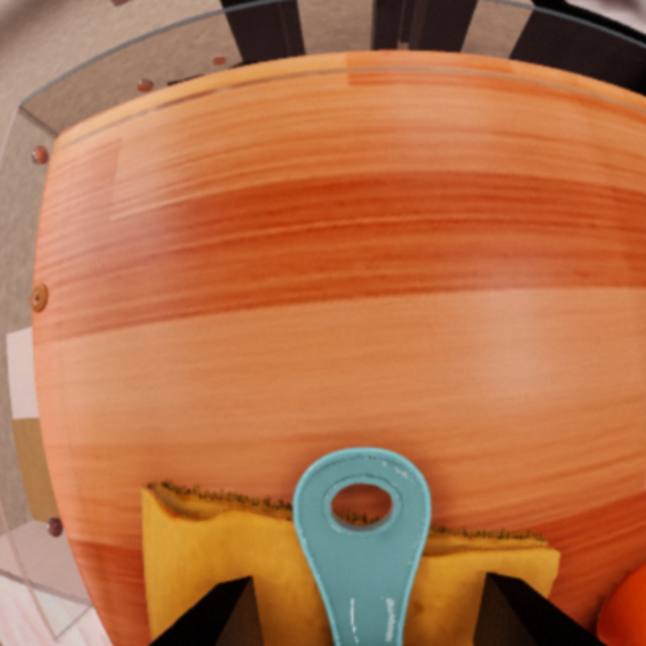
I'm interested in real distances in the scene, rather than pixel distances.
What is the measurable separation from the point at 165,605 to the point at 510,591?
8.8cm

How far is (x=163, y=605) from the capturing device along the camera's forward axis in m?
0.070

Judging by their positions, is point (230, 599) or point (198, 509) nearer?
point (230, 599)

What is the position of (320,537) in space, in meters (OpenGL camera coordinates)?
(-0.001, -0.046, -0.069)

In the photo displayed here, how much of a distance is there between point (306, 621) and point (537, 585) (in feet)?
0.205

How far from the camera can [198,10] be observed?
0.672 meters

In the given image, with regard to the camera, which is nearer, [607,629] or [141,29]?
[607,629]

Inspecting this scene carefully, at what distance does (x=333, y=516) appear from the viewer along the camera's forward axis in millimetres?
69

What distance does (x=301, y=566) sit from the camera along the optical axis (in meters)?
0.071

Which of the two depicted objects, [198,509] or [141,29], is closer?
[198,509]

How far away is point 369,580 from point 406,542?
0.013 metres

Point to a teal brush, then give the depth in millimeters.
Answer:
(357,572), 67 millimeters

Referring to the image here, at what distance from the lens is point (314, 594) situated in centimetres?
7.0

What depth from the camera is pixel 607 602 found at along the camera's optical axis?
6.2 centimetres

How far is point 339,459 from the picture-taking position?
71mm

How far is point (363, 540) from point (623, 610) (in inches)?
3.49

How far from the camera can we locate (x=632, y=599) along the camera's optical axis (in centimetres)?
5.4

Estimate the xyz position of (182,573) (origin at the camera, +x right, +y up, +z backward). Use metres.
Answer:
(-0.037, -0.060, -0.069)
